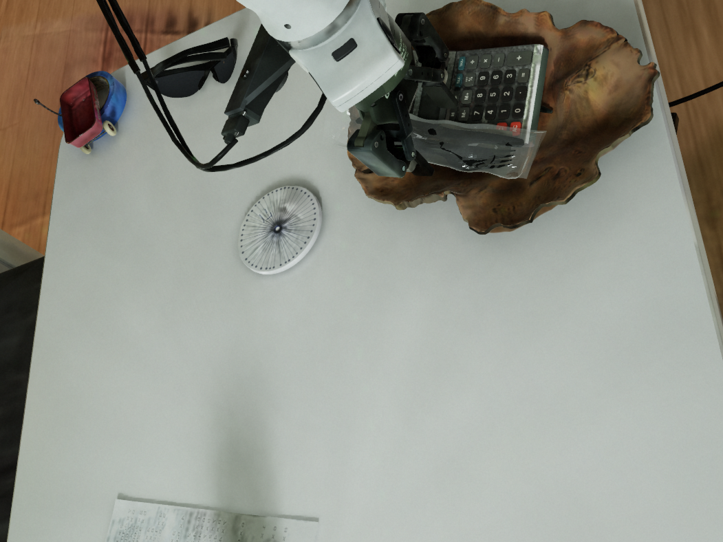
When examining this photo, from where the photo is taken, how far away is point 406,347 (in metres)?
0.974

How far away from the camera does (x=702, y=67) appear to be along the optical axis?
182.3 centimetres

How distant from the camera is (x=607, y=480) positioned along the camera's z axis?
2.695 feet

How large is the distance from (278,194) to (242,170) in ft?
0.264

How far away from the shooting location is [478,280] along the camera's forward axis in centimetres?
96.6

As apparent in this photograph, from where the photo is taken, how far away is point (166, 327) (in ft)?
3.763

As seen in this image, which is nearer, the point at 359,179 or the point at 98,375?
the point at 359,179

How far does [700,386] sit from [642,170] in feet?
0.691

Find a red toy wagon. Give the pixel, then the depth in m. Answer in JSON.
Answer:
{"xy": [75, 115], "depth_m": 1.367}

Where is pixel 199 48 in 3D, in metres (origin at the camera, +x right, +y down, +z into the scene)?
(-0.189, -0.260, 1.240)

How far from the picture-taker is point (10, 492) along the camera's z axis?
146.8 cm

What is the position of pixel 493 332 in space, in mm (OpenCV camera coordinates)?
(116, 54, 934)

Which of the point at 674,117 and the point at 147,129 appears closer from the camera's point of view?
the point at 147,129

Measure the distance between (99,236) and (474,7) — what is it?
52.8 cm

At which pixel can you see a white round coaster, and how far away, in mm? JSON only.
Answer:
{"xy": [292, 219], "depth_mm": 1111}

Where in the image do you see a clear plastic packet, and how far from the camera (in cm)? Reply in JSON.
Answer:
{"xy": [475, 155], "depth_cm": 98.5}

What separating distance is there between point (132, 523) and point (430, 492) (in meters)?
0.327

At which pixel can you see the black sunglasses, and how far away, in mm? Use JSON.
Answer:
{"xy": [182, 84], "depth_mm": 1312}

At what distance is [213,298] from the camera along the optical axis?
1.130 meters

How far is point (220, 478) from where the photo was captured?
101.7 centimetres

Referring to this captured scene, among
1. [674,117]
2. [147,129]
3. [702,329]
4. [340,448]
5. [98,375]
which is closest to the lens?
[702,329]
